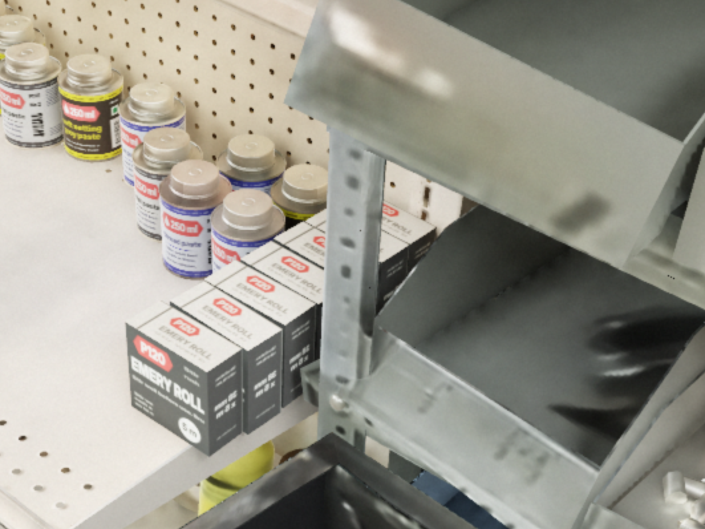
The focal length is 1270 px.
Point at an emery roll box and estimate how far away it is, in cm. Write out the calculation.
Pixel: (163, 360)
Opposite edges: (126, 337), (242, 413)
Size in the image = √((242 − 126)² + (413 − 337)²) = 139 px
Actual size ≈ 10.8 cm
Distance = focal length × actual size ÷ size in the image = 1270 × 10.8 ÷ 139 = 98.7 cm
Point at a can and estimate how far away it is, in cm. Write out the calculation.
Pixel: (27, 108)
Opposite edges: (28, 42), (30, 150)
Size in the image = √((30 − 28)² + (150 − 42)²) = 108 px
Actual size ≈ 11.0 cm
Distance = focal length × actual size ÷ size in the image = 1270 × 11.0 ÷ 108 = 129.4 cm
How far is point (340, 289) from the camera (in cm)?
93.1
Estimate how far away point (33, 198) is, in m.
1.253
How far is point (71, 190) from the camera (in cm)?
126.9
